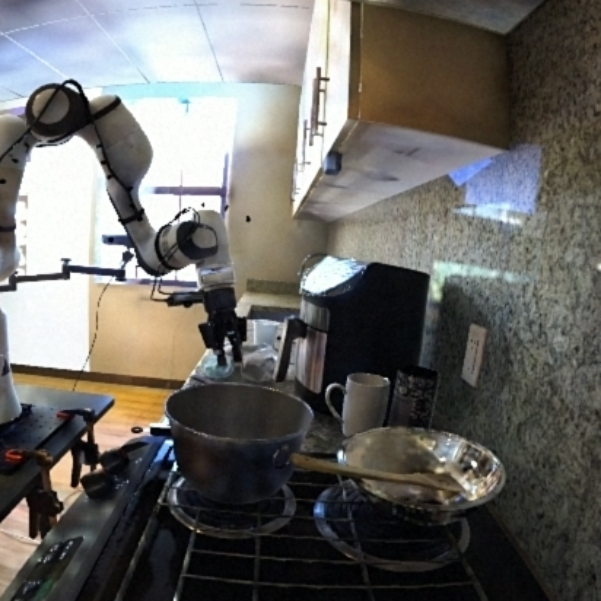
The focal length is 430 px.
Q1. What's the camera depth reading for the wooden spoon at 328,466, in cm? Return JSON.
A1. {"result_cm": 47.7}

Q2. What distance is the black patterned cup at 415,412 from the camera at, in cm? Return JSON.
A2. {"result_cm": 78.5}

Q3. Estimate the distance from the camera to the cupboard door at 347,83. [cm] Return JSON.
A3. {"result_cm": 66.3}

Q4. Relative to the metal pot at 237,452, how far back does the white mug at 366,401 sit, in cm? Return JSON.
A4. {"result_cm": 35.5}

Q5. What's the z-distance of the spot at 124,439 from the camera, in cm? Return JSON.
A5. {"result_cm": 241.7}

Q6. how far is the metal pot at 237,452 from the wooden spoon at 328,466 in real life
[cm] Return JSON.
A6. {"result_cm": 11.0}

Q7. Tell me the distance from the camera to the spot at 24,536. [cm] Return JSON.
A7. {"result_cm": 135.5}

